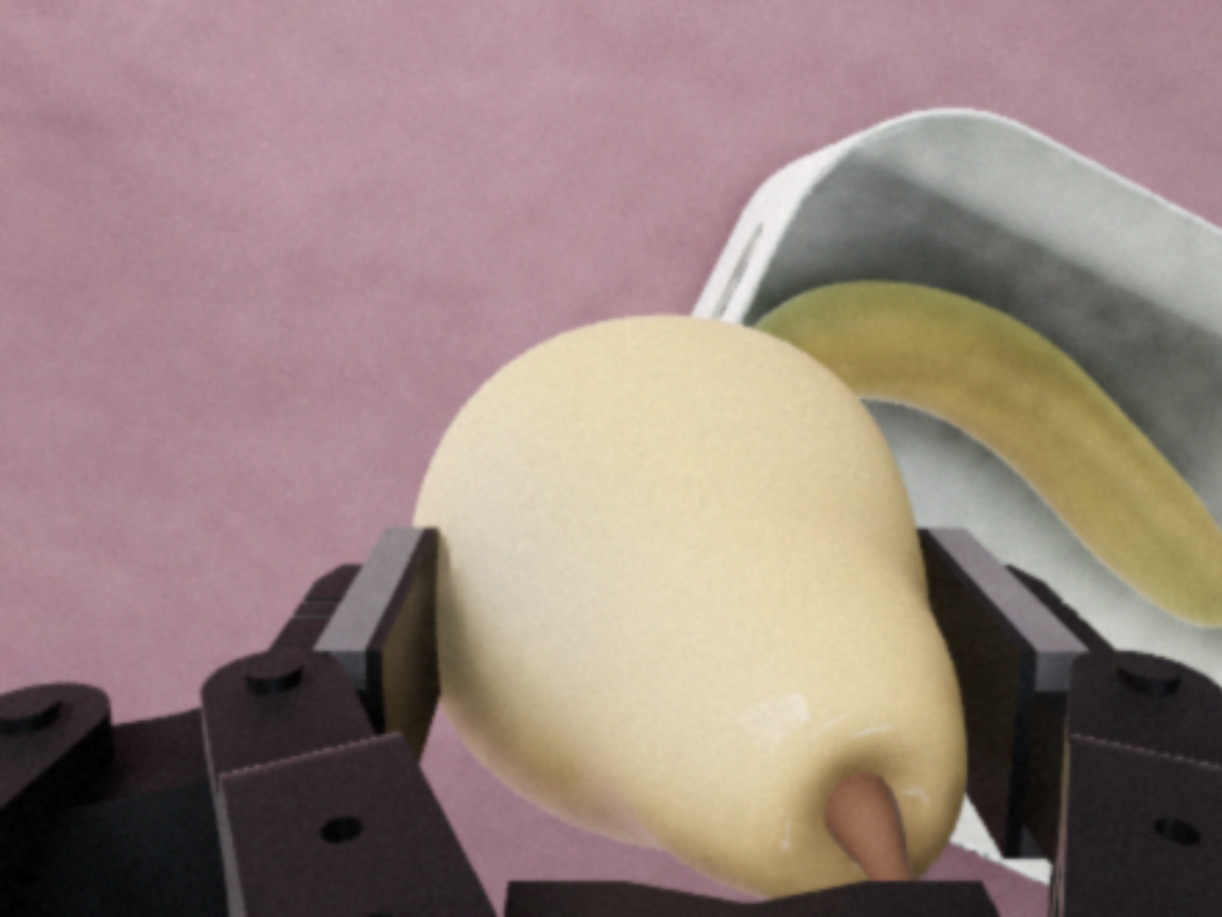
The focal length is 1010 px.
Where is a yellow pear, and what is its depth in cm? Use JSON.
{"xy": [658, 646], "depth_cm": 9.4}
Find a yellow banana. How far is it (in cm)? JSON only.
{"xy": [921, 328], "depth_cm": 29.8}
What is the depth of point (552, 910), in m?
0.06
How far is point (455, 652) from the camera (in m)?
0.12
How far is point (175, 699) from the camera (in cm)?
36.1
